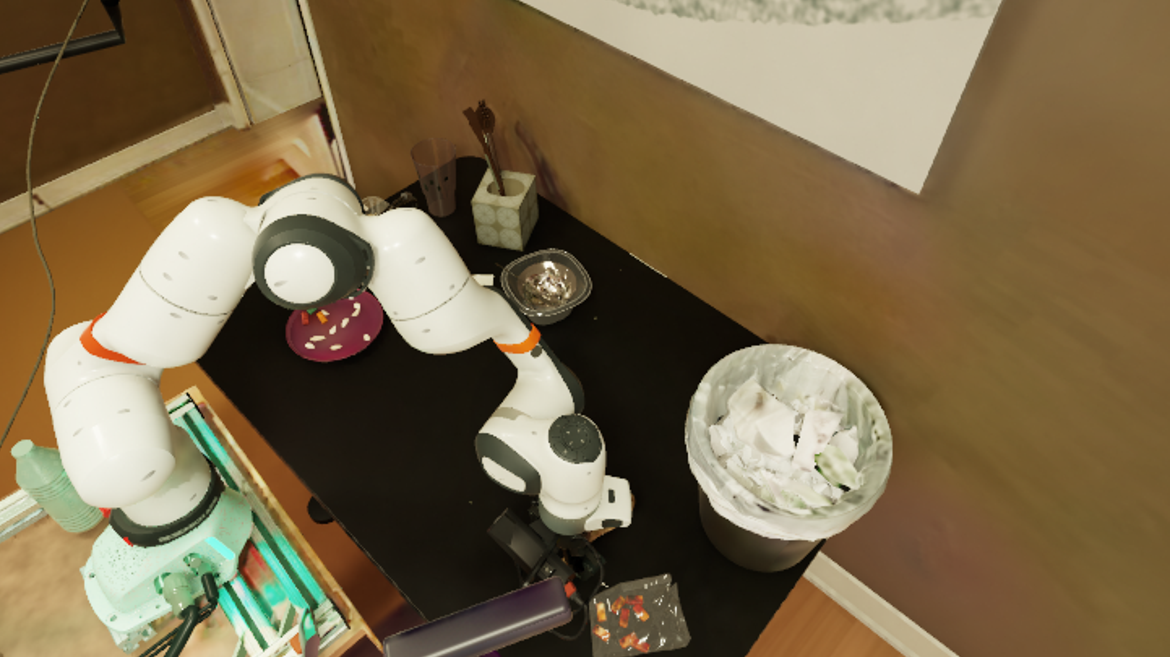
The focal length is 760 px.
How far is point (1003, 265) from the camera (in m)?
1.106
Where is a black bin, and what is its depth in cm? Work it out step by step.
Position in the image: (765, 433)
Edge pixels: (717, 363), (838, 533)
Span in pixels = sqrt((838 - 717)^2 + (533 - 363)^2) = 209 px
Actual span ≈ 28.4 cm
Distance = focal length * actual span / span in pixels = 760 * 28.4 / 209 = 103.3 cm
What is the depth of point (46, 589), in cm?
111.6
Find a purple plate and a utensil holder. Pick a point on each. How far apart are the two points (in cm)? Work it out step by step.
Purple plate: pixel (370, 322), depth ≈ 154.9 cm
Utensil holder: pixel (490, 216), depth ≈ 165.1 cm
Gap in the image plane ≈ 31.5 cm
Depth gap = 165.1 - 154.9 = 10.2 cm
Distance = sqrt(gap in the image plane^2 + depth gap^2) = sqrt(31.5^2 + 10.2^2) = 33.1 cm
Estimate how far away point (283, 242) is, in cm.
77.6
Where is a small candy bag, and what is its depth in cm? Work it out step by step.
Position in the image: (633, 626)
Edge pixels: (590, 627), (681, 609)
Span in pixels = sqrt((681 - 590)^2 + (627 - 609)^2) = 93 px
Actual span ≈ 13.7 cm
Distance = focal length * actual span / span in pixels = 760 * 13.7 / 93 = 112.0 cm
